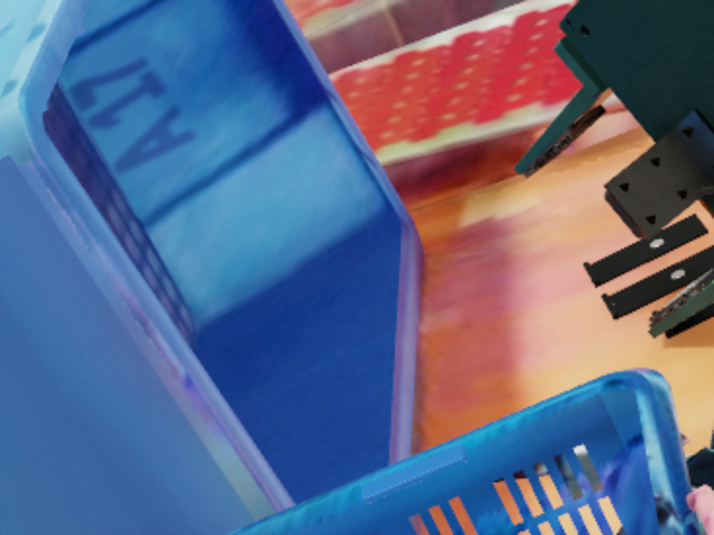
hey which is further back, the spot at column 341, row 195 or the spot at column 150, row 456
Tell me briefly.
the spot at column 341, row 195
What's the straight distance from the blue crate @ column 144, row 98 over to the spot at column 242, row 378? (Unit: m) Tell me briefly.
Straight line: 0.144 m.
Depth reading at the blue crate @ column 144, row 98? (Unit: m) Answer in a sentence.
The depth is 1.014 m.
